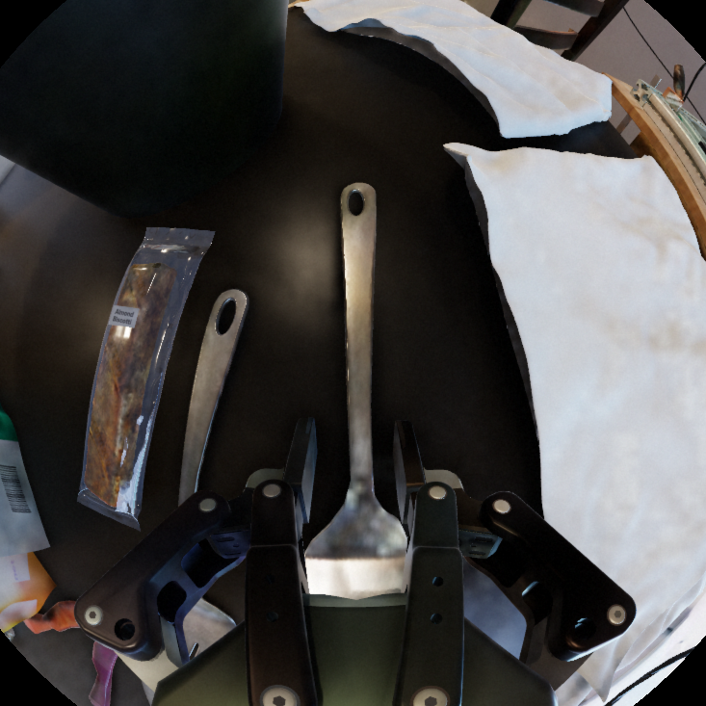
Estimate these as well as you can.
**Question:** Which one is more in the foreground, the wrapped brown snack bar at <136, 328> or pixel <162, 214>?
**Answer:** Closer: the wrapped brown snack bar at <136, 328>

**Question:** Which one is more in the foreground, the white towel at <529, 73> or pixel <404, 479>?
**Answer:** Closer: pixel <404, 479>

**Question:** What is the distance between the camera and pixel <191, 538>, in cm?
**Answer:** 6.5 cm from the camera.

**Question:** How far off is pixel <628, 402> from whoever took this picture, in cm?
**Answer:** Depth: 11.8 cm.

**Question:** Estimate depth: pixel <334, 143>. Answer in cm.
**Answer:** It's 16.6 cm away.

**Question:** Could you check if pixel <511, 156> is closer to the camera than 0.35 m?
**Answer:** Yes.

